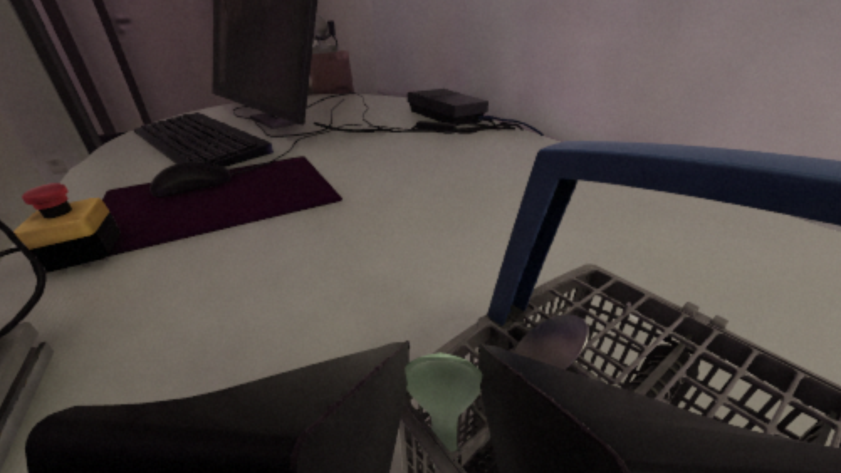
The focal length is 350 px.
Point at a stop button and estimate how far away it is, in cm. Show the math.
Position in the image: (74, 225)
Edges: (54, 183), (75, 265)
Size in the image = √((75 - 54)² + (265 - 183)²) = 85 px
Physical size ≈ 9.9 cm
Depth = focal length × physical size / size in the image = 350 × 9.9 / 85 = 40.8 cm
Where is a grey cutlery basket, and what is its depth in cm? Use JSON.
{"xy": [778, 183], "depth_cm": 7.5}
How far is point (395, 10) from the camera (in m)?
1.384
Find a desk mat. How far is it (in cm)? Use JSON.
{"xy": [247, 203], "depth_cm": 55.8}
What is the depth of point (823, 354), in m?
0.293
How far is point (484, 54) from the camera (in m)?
0.990
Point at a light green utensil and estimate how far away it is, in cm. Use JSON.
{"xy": [430, 376], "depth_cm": 11.2}
